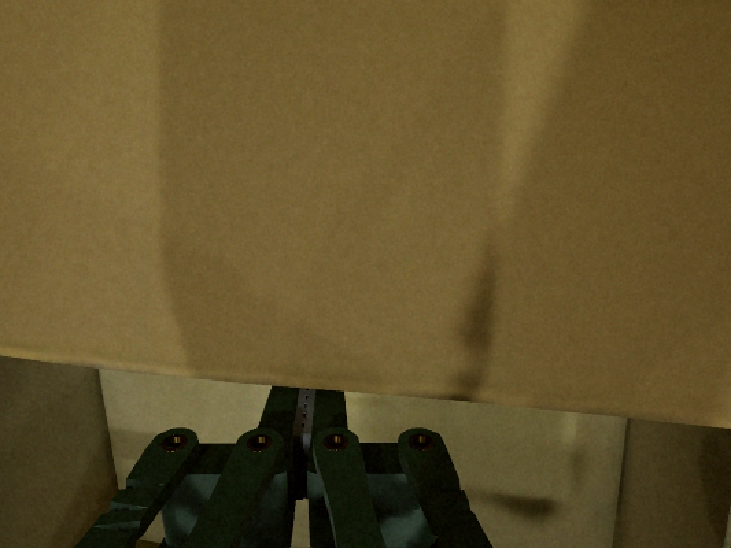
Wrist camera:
Input: What's the distance from my viewpoint to the spot at pixel <189, 518>? [m] A rough figure will do.
Output: 0.14
Input: For the spot at pixel <202, 437> and the spot at pixel <266, 508>, whose distance to the camera is larger?
Output: spot at pixel <202, 437>
Input: Range to the spot at pixel <346, 389>? [m] A rough figure will do.
Output: 0.16
